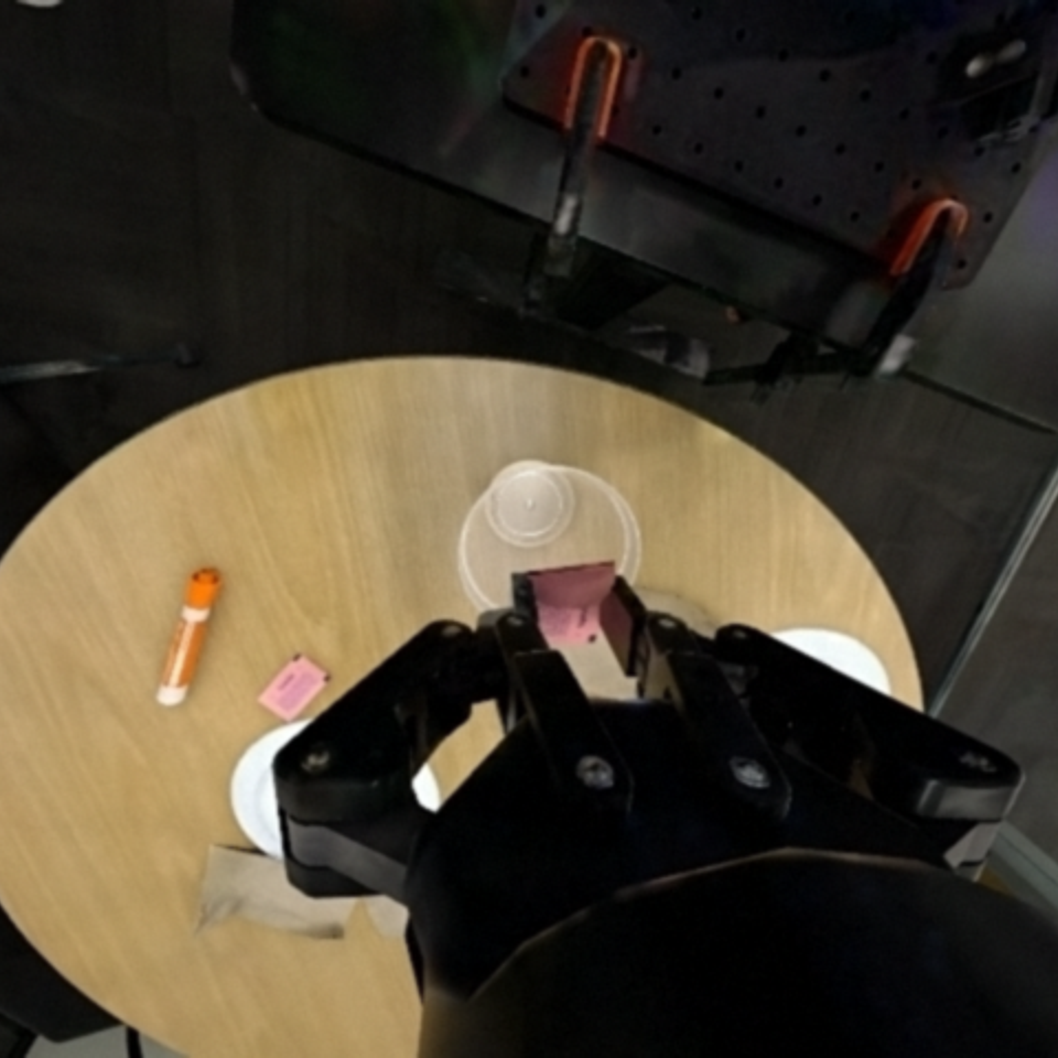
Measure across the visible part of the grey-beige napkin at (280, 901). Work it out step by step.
Physical size ≈ 14.4 cm
Edge pixels: (200, 890), (350, 912)
Size in pixels = √((350 - 200)² + (912 - 890)²) = 152 px
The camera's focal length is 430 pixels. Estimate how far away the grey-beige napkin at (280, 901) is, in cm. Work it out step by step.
Depth = focal length × physical size / size in pixels = 430 × 14.4 / 152 = 40.7 cm
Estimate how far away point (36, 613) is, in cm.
33.4
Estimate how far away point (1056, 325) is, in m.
0.280
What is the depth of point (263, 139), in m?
0.834
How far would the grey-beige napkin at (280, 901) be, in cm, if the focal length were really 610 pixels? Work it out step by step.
Depth = focal length × physical size / size in pixels = 610 × 14.4 / 152 = 57.8 cm
